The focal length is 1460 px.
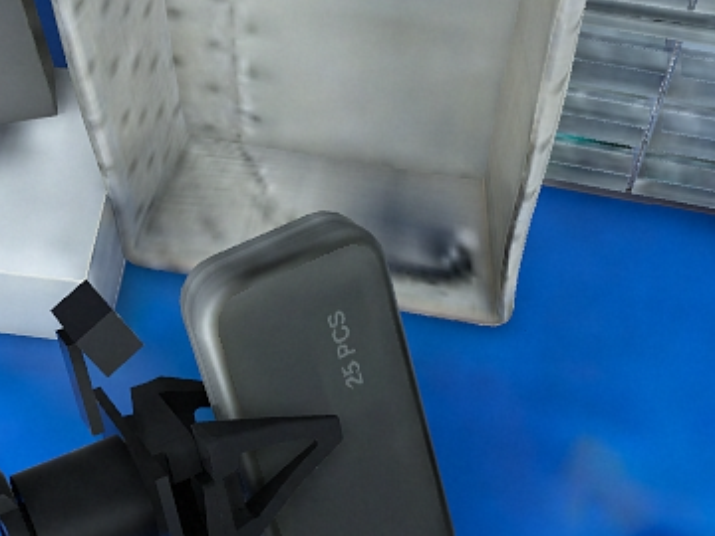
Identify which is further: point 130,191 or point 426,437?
point 130,191

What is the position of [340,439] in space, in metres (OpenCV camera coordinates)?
(-0.008, 0.084, 0.719)

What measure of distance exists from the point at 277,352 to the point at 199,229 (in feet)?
0.801

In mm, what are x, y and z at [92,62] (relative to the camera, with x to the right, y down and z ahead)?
(-135, -105, 736)

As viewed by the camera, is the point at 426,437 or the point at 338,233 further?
the point at 426,437

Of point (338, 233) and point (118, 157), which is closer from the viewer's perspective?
point (338, 233)

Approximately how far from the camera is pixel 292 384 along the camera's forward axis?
69.9cm

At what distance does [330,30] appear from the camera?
799 mm

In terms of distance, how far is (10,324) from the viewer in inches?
34.81

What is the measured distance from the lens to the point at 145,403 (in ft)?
2.344

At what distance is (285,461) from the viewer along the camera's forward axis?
28.00 inches

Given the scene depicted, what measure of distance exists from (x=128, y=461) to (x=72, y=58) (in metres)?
0.202

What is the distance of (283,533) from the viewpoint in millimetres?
724

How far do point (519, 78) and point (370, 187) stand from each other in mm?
174

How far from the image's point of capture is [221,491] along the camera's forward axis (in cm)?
67.4

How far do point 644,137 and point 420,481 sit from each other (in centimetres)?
26.6

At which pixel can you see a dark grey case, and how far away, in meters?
(243, 306), 0.674 meters

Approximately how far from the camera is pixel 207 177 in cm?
92.6
